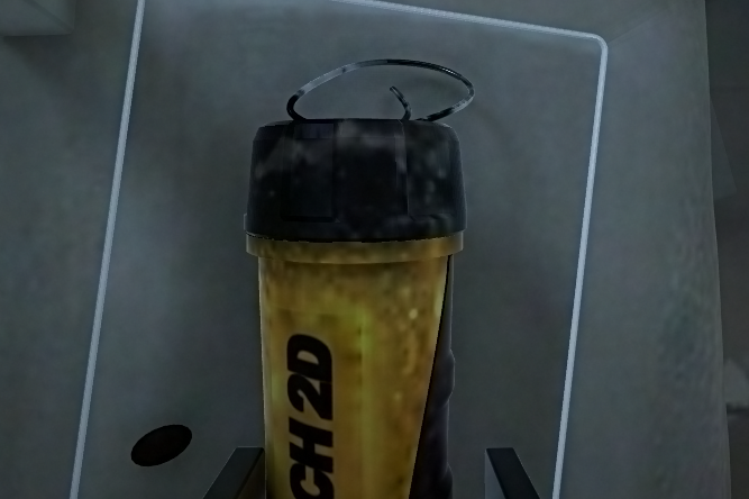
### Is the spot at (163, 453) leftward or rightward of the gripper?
Left.

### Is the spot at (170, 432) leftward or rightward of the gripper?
Left.

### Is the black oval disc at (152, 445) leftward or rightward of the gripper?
Left.

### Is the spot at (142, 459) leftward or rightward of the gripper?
Left.

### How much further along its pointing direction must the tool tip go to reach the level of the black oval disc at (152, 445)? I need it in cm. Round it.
2 cm.

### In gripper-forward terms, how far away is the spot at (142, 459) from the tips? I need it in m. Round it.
0.02 m.

